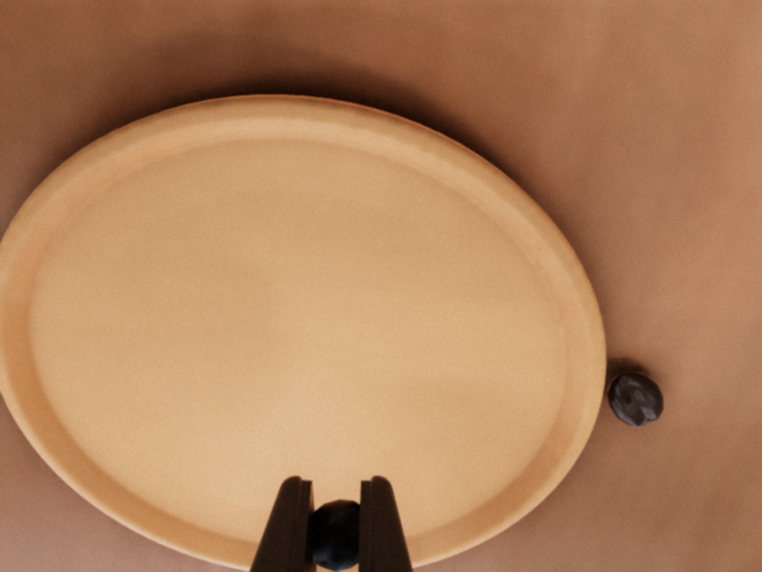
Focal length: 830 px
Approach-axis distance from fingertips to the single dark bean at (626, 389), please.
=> 2.7 cm in the pointing direction.
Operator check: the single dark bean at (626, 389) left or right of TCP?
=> Right, judging by the image.
